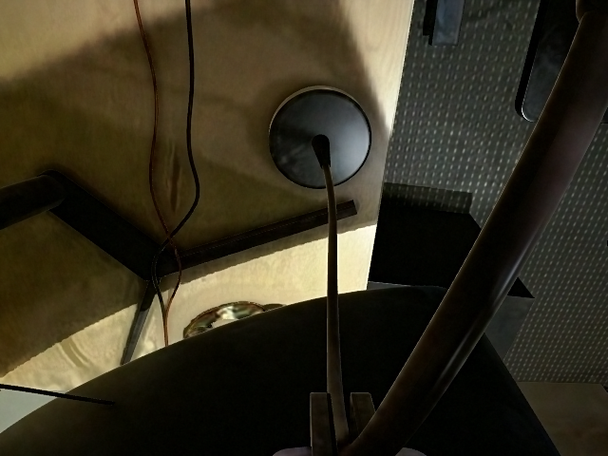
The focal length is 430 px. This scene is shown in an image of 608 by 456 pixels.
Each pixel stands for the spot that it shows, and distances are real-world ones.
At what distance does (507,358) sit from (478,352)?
1638mm

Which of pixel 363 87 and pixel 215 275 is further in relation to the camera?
pixel 215 275

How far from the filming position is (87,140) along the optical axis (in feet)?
1.660

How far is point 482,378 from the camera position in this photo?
0.325 meters

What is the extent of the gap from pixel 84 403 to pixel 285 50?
17.27 inches

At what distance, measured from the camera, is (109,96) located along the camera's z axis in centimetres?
48.2

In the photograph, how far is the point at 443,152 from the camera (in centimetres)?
131.9

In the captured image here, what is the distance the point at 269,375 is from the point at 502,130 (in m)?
1.191

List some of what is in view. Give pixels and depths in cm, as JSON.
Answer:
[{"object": "black gooseneck desk lamp", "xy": [303, 125], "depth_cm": 47.9}]

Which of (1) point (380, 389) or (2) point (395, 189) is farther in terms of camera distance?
(2) point (395, 189)

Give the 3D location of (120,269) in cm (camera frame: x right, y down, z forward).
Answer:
(-25.8, 5.8, 59.8)

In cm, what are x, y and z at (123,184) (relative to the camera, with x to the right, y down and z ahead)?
(-22.7, -5.4, 53.5)

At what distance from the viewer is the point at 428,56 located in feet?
3.873

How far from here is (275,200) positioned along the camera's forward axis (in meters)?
0.550

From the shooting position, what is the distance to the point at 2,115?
490 millimetres

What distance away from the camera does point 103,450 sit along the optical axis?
1.206ft

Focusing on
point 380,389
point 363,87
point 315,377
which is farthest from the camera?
point 363,87

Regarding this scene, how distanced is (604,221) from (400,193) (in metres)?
0.720
